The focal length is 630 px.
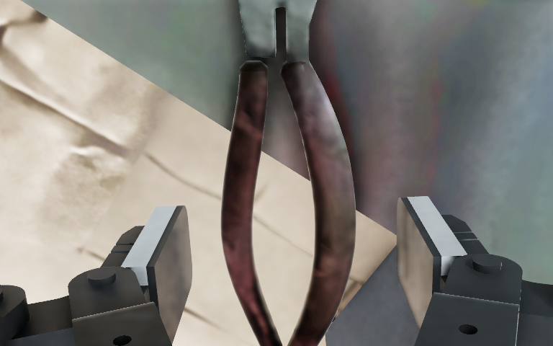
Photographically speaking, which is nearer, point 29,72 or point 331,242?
point 331,242

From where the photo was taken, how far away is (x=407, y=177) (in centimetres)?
18.1

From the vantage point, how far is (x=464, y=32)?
6.48 inches

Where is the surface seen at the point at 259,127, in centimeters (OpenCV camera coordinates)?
(-0.4, -1.2, 16.6)

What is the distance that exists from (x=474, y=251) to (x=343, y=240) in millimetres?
53

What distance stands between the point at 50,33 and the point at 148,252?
400 millimetres

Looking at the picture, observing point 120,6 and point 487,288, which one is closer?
point 487,288

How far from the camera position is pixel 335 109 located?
0.569 ft

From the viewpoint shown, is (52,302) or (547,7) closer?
(52,302)

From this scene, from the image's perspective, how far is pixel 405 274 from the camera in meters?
0.149

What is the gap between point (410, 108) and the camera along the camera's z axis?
0.173 m

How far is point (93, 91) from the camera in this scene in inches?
19.48

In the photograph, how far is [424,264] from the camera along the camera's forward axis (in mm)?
128

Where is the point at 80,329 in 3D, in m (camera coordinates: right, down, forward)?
(-0.028, 0.022, 0.089)

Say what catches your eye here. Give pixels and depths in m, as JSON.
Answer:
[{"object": "red handled pliers", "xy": [328, 170], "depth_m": 0.170}]

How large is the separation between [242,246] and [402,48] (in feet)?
0.230

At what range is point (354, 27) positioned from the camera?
164 mm

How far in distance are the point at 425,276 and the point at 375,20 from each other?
0.071m
